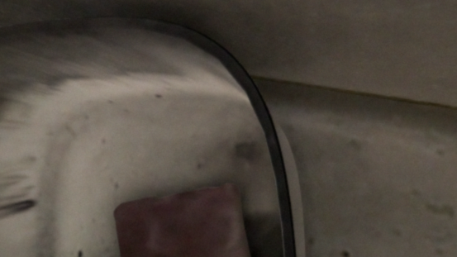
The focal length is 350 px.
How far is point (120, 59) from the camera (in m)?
0.182
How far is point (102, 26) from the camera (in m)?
0.142
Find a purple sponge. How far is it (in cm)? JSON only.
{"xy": [176, 252], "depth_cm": 24.0}
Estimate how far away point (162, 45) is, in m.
0.154
